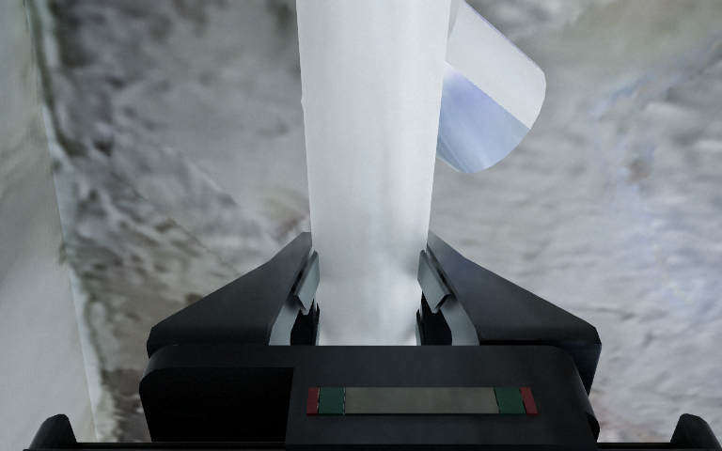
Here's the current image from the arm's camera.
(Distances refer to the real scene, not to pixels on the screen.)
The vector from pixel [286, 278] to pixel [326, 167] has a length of 1 inch.
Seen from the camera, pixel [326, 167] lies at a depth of 5 inches.
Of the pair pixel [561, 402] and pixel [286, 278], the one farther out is pixel [286, 278].
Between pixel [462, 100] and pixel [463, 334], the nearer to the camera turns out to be pixel [463, 334].
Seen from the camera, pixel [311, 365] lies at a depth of 4 inches.
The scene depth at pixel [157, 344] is 4 inches.
